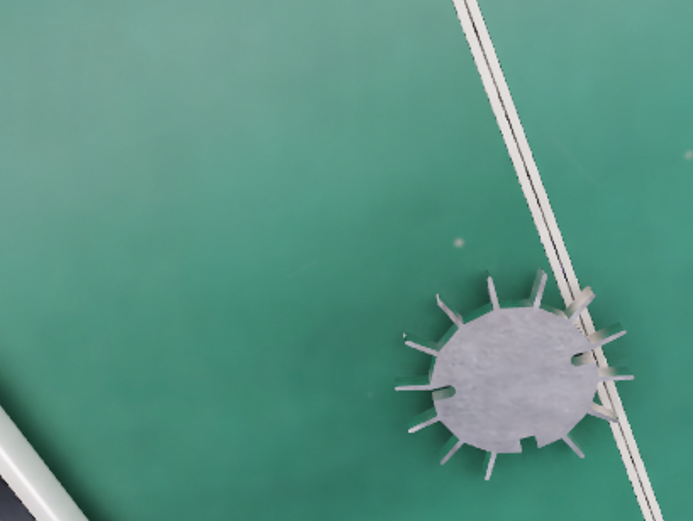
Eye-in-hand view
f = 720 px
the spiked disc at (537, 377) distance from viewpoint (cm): 14.4
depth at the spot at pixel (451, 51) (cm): 12.5
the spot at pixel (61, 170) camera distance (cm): 13.4
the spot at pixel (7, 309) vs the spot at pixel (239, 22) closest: spot at pixel (239, 22)
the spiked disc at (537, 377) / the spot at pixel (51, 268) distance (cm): 9.8
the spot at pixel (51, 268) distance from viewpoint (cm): 14.1
